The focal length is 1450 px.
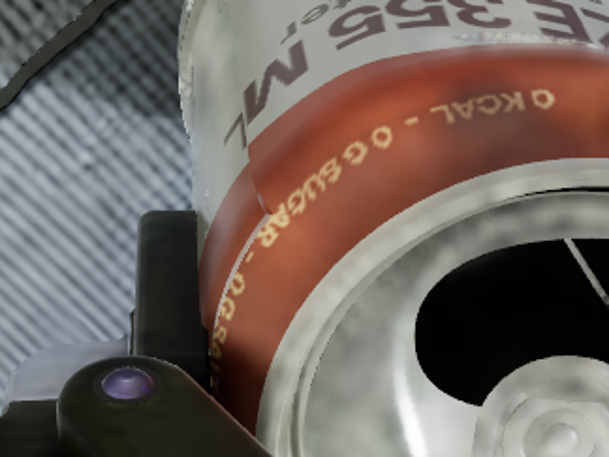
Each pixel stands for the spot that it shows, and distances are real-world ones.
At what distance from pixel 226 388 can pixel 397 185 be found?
0.03 m

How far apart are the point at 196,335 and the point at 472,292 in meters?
0.08

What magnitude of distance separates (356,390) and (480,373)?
0.202ft

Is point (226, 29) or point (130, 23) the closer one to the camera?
point (226, 29)

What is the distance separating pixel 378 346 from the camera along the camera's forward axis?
12.8cm

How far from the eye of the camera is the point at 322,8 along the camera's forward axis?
158mm

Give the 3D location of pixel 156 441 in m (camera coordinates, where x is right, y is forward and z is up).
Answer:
(-0.012, 0.115, -0.017)

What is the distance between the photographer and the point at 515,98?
126 millimetres

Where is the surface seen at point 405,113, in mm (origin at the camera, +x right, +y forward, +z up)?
(9, 127, 10)

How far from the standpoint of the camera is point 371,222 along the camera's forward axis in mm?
123

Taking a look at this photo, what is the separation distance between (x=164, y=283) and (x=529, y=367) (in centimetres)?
3.9

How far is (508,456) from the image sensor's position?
132 mm

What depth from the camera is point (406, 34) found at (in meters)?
0.14

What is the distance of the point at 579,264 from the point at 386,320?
7.6 cm

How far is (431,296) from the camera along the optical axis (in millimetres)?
209

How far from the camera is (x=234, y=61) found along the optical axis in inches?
6.83

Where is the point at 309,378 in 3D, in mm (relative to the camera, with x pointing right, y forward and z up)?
(0, 130, -13)

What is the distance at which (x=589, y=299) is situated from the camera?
0.19 m
